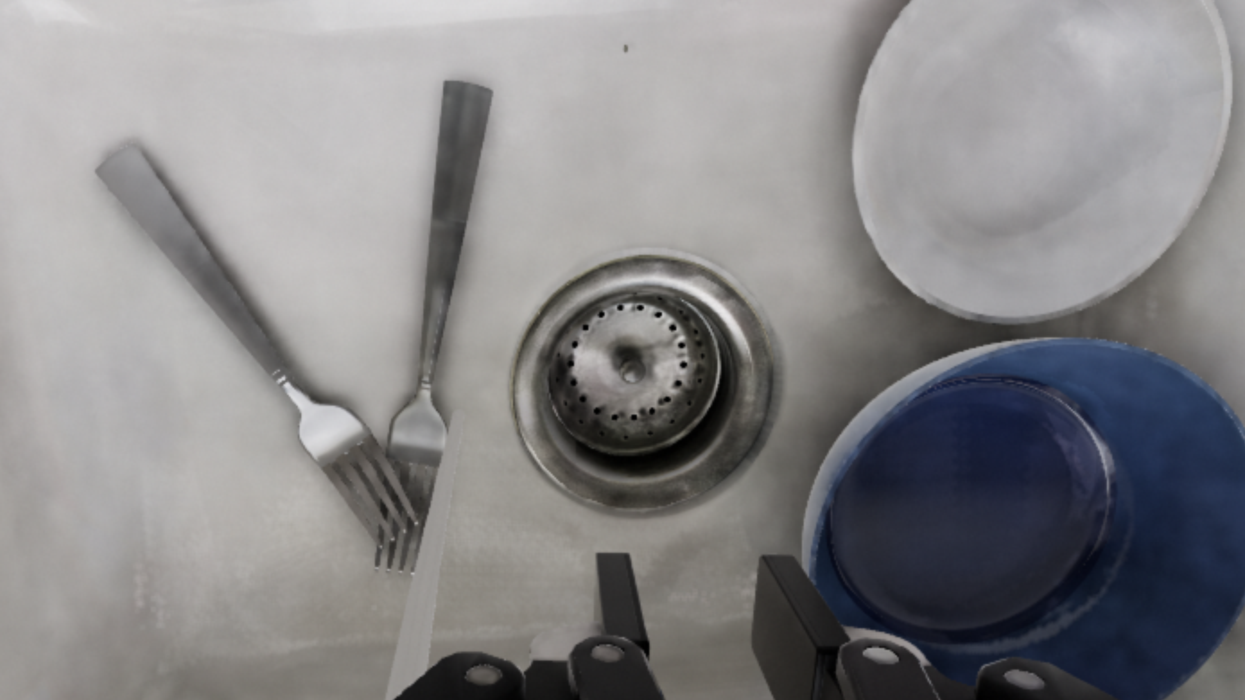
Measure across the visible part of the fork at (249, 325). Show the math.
Real size: about 18.8 cm
Opposite edges: (116, 151), (407, 531)
Size in the image = sqrt((407 - 116)^2 + (531 - 151)^2) = 479 px
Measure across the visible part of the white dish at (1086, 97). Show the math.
Real size: about 13.6 cm
Opposite edges: (882, 40), (1201, 200)
Size in the image = sqrt((1201 - 882)^2 + (200 - 40)^2) = 357 px
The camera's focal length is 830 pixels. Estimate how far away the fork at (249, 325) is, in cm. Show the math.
Distance = focal length * real size / size in the image = 830 * 18.8 / 479 = 32.6 cm
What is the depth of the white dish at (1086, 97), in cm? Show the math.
Distance = focal length * real size / size in the image = 830 * 13.6 / 357 = 31.6 cm
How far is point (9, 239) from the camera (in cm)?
31.6
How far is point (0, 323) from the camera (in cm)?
31.7
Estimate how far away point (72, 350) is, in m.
0.338
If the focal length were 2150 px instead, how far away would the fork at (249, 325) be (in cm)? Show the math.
Distance = focal length * real size / size in the image = 2150 * 18.8 / 479 = 84.4 cm
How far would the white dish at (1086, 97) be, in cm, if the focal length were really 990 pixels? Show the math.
Distance = focal length * real size / size in the image = 990 * 13.6 / 357 = 37.7 cm
